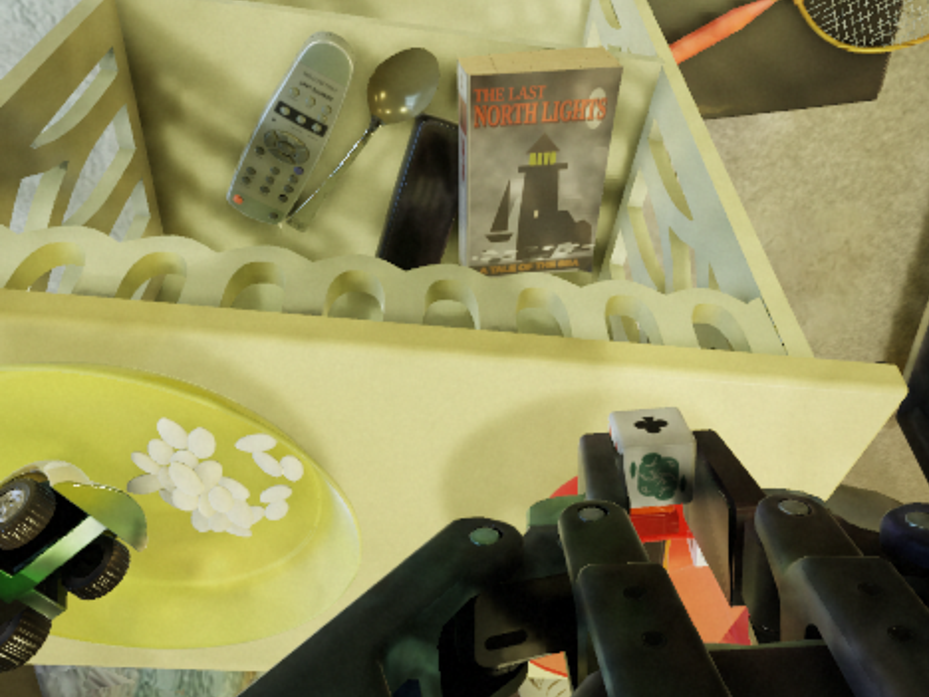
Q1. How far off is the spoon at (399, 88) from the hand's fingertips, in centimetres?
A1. 44.3 centimetres.

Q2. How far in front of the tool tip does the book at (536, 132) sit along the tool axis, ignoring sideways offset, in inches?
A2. That'd be 15.5 inches.

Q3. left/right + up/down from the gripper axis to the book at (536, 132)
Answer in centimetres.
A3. Go 0.8 centimetres to the left and 8.0 centimetres up.

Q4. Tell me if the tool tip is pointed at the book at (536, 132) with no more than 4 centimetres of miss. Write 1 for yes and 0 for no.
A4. 0

